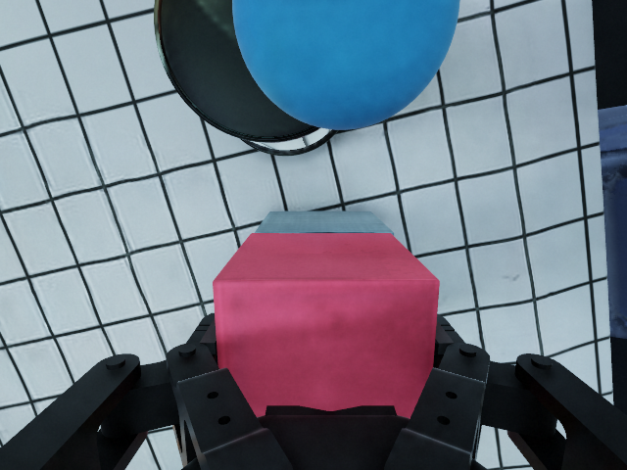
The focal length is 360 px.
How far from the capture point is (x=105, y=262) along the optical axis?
25.3 centimetres

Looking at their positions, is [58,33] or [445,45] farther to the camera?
[58,33]

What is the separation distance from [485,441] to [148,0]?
1.288 ft

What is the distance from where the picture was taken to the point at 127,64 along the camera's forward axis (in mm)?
225

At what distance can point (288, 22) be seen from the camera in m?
0.080

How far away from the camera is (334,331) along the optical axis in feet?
0.371

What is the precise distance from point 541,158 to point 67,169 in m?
0.315

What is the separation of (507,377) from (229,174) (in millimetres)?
195

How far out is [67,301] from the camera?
26.0 cm

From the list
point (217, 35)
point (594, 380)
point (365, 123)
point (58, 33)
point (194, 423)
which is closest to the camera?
point (194, 423)

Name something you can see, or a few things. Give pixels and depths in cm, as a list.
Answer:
- light blue cube (320, 221): 20.7 cm

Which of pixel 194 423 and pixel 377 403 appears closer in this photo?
pixel 194 423

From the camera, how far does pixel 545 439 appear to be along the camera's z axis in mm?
100

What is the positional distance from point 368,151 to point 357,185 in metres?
0.024

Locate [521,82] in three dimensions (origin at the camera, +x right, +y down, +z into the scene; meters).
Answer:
(0.132, -0.097, 0.228)

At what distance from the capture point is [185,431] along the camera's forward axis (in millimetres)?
84

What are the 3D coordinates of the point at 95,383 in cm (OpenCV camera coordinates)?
(-5.6, 3.8, 9.3)

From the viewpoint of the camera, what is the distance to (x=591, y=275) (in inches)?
10.09
